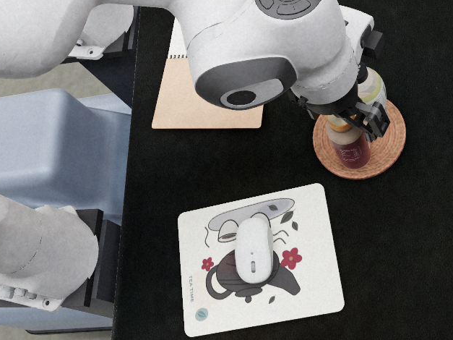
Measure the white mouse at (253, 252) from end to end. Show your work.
True size ~ 10.4 cm
Edges: (253, 217), (253, 283)
Apparent size = 283 - 217 = 66 px
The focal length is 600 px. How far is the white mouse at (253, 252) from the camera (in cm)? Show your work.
Distance from the camera = focal length * true size / apparent size = 600 * 10.4 / 66 = 94.5 cm
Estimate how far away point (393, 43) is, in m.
1.068
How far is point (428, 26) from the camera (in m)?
1.063
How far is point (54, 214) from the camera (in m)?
1.016
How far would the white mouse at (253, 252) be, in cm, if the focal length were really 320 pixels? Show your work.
Distance from the camera = focal length * true size / apparent size = 320 * 10.4 / 66 = 50.4 cm
